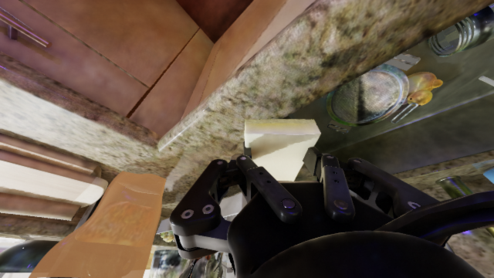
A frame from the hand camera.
<question>Shift the hand to face the orange bag at (134,207): how much over and up or down? Give it in inches.</question>
<answer>10.5 to the left, 6.9 down</answer>
<question>How far must the jaws travel forward to reach the level of the orange bag at (134,207)? Give it in inches. Digits only.</question>
<answer>3.1</answer>
